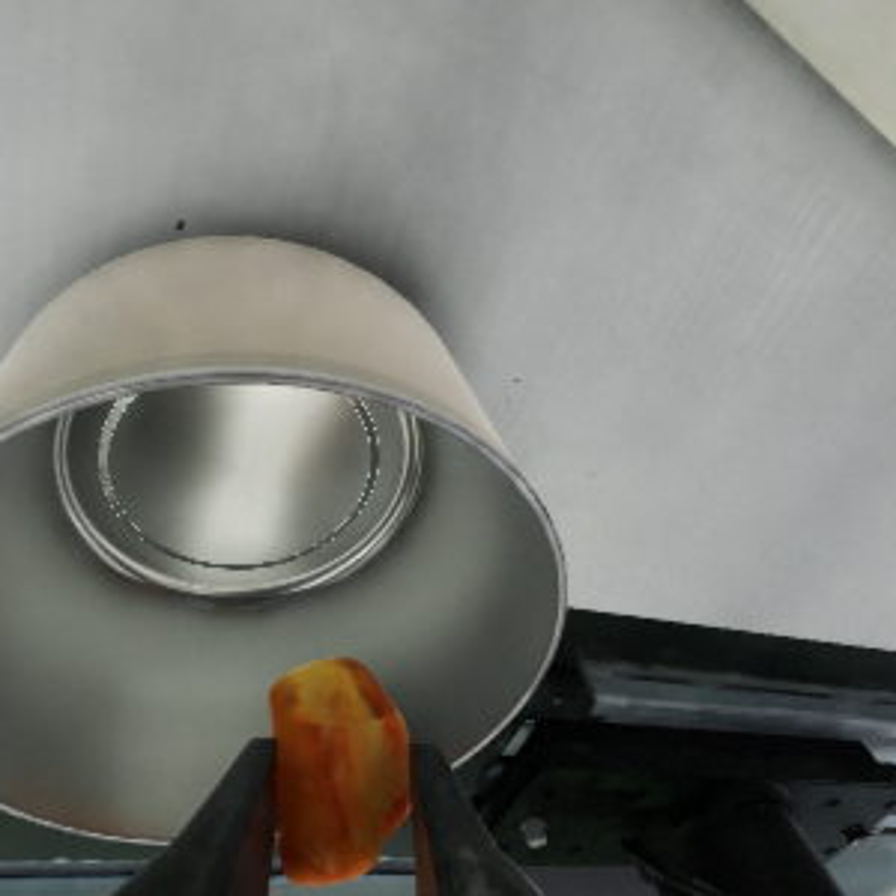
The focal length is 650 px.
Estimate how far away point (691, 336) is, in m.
0.170
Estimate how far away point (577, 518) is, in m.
0.199
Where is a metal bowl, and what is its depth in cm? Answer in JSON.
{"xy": [141, 646], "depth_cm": 16.4}
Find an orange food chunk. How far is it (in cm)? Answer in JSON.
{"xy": [362, 804], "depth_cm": 10.9}
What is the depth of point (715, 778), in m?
0.254
